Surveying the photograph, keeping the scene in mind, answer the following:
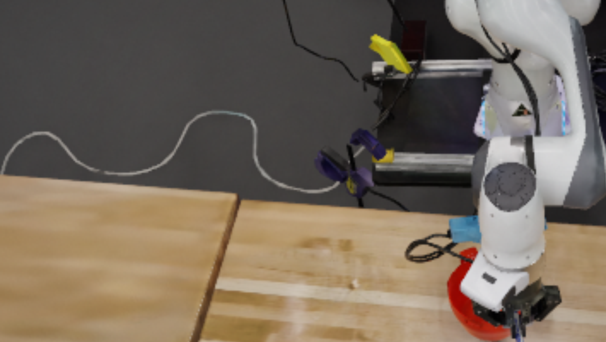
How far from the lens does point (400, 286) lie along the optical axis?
2071 millimetres

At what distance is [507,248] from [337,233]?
1.970 feet

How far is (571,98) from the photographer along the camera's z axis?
1.629m

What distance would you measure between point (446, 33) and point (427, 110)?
0.231m

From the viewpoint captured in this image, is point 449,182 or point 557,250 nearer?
point 557,250

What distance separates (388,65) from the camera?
7.993ft

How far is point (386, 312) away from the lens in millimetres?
2040

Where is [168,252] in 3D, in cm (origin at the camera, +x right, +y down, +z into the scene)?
(-24.6, 14.8, 219.2)

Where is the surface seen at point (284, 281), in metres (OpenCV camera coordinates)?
(-0.033, 0.193, 2.113)

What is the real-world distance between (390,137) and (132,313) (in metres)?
0.624

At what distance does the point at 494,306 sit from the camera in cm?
163.6

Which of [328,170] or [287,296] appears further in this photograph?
[328,170]

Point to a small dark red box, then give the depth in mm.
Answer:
[408, 45], 2446 mm

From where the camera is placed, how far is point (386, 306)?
6.716 ft

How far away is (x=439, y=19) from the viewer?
256.4 cm

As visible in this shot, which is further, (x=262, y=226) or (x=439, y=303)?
(x=262, y=226)

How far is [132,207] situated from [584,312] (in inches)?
33.65

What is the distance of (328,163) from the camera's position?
243.6 cm
